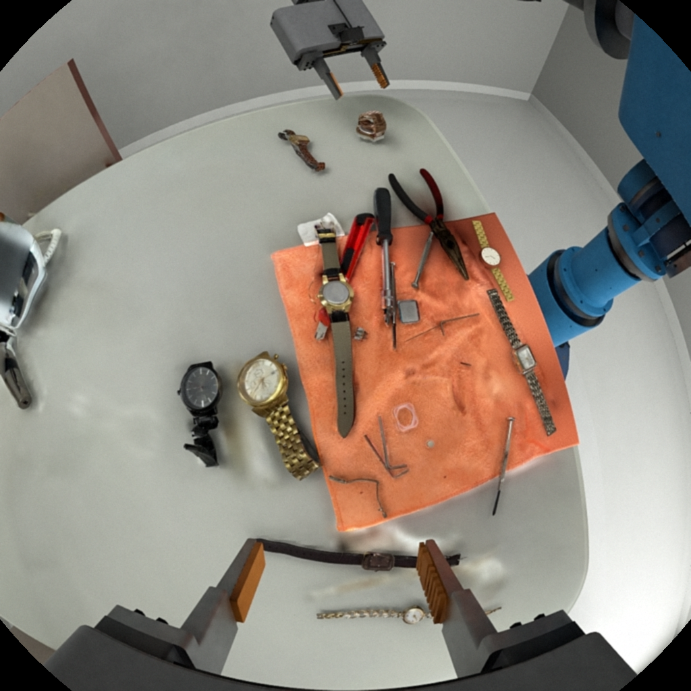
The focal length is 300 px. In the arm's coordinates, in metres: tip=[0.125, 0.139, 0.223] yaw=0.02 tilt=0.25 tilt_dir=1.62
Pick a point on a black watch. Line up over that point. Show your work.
Black watch: at (207, 380)
Where the gripper would land: (344, 491)
Gap right in the picture ~ -0.127 m
Gap up in the picture ~ 0.098 m
Picture right, in the arm's axes = (cos(yaw), sin(yaw)) = (cos(0.02), sin(0.02)) = (1.000, 0.020)
Picture up, in the arm's axes = (-sin(yaw), cos(yaw)) = (-0.020, 1.000)
Move = gap right * picture right + gap up * picture up = -0.127 * (1.000, 0.020) + 0.098 * (-0.020, 1.000) = (-0.129, 0.095) m
Target = tip + move = (0.125, 0.139) + (-0.129, 0.095) = (-0.004, 0.234) m
Distance to move = sqrt((-0.129)**2 + 0.095**2) = 0.160 m
Lined up before the move (within 0.02 m)? 0.160 >= 0.02, so no
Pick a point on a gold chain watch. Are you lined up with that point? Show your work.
Gold chain watch: at (409, 617)
Where the gripper would land: (344, 491)
Gap right in the picture ~ 0.063 m
Gap up in the picture ~ -0.140 m
Picture right, in the arm's axes = (cos(yaw), sin(yaw)) = (cos(0.02), sin(0.02)) = (1.000, 0.020)
Picture up, in the arm's axes = (-sin(yaw), cos(yaw)) = (-0.020, 1.000)
Move = gap right * picture right + gap up * picture up = 0.063 * (1.000, 0.020) + (-0.140) * (-0.020, 1.000) = (0.066, -0.139) m
Target = tip + move = (0.125, 0.139) + (0.066, -0.139) = (0.191, 0.000) m
Distance to move = sqrt(0.066**2 + (-0.139)**2) = 0.154 m
Lined up (within 0.02 m)? 0.154 >= 0.02, so no
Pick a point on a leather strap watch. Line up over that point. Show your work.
Leather strap watch: at (333, 291)
Where the gripper would land: (344, 491)
Gap right in the picture ~ -0.010 m
Gap up in the picture ~ 0.180 m
Picture right, in the arm's axes = (cos(yaw), sin(yaw)) = (cos(0.02), sin(0.02)) = (1.000, 0.020)
Picture up, in the arm's axes = (-sin(yaw), cos(yaw)) = (-0.020, 1.000)
Move = gap right * picture right + gap up * picture up = -0.010 * (1.000, 0.020) + 0.180 * (-0.020, 1.000) = (-0.014, 0.180) m
Target = tip + move = (0.125, 0.139) + (-0.014, 0.180) = (0.111, 0.319) m
Distance to move = sqrt((-0.014)**2 + 0.180**2) = 0.181 m
Lined up before the move (within 0.02 m)? 0.181 >= 0.02, so no
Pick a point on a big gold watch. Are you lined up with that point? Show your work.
Big gold watch: at (260, 387)
Where the gripper would land: (344, 491)
Gap right in the picture ~ -0.073 m
Gap up in the picture ~ 0.092 m
Picture right, in the arm's axes = (cos(yaw), sin(yaw)) = (cos(0.02), sin(0.02)) = (1.000, 0.020)
Picture up, in the arm's axes = (-sin(yaw), cos(yaw)) = (-0.020, 1.000)
Move = gap right * picture right + gap up * picture up = -0.073 * (1.000, 0.020) + 0.092 * (-0.020, 1.000) = (-0.075, 0.091) m
Target = tip + move = (0.125, 0.139) + (-0.075, 0.091) = (0.050, 0.230) m
Distance to move = sqrt((-0.075)**2 + 0.091**2) = 0.118 m
Lined up (within 0.02 m)? 0.118 >= 0.02, so no
